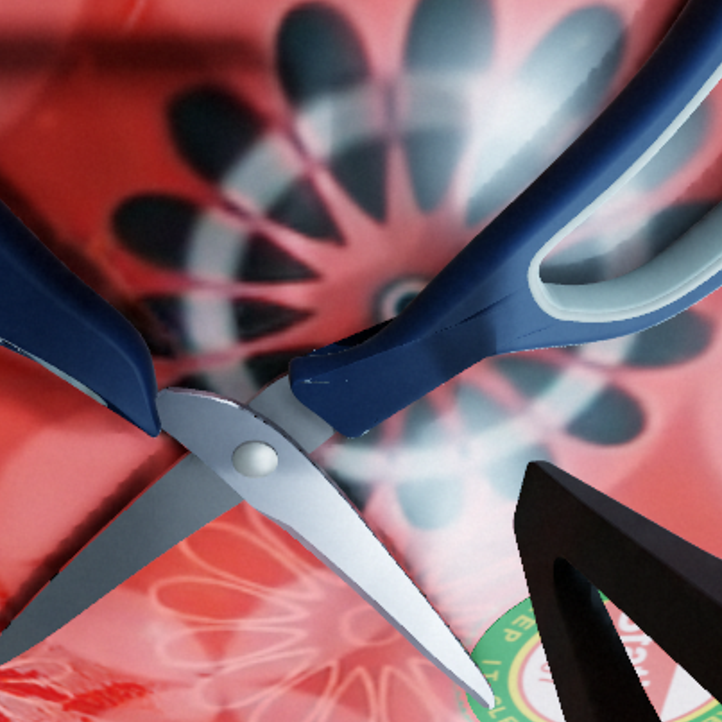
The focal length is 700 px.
camera to the spot at pixel [463, 142] longer than camera to the spot at pixel [472, 369]? Return a boolean. false
What distance is the spot at pixel [163, 497] from the camera at? A rough figure will do. 5 inches
Checking: how far is the spot at pixel [36, 608] from my camera right now? A rough figure will do. 6 inches
For this image, determine the depth of the blue handled scissors at pixel [321, 395]. A rough figure will do. 5 inches
i need the depth for the spot at pixel [300, 97]
A rough figure will do. 4 inches
Depth of the spot at pixel [549, 296] from the viewer? A rough figure will do. 5 inches
For this image, determine the depth of the spot at pixel [6, 396]. A rough figure will do. 5 inches
How far is the spot at pixel [6, 396] located from the spot at pixel [549, 296]? A rough figure will do. 4 inches
